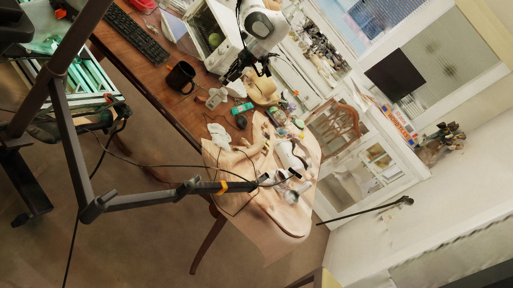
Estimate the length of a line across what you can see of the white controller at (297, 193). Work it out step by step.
Actual size ≈ 12.3 cm
Opposite edges: (285, 199), (311, 187)
Apparent size = √((311 - 285)² + (199 - 187)²) = 29 px
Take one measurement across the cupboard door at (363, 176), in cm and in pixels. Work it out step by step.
Actual size ≈ 85.8 cm
Opposite edges: (322, 205), (397, 154)
Apparent size = √((397 - 322)² + (205 - 154)²) = 91 px
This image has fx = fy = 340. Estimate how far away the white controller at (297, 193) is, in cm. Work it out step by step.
Distance from the camera = focal length · actual size / apparent size = 340 · 12.3 / 29 = 144.2 cm
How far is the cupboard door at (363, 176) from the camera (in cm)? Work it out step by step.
Distance from the camera = focal length · actual size / apparent size = 340 · 85.8 / 91 = 320.6 cm
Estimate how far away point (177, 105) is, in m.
1.298
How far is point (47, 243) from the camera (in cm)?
141.7
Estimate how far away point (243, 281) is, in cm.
210.8
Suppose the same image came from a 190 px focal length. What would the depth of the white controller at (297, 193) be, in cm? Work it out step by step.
Distance from the camera = focal length · actual size / apparent size = 190 · 12.3 / 29 = 80.6 cm
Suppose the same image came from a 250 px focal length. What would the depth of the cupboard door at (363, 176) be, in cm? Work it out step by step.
Distance from the camera = focal length · actual size / apparent size = 250 · 85.8 / 91 = 235.7 cm
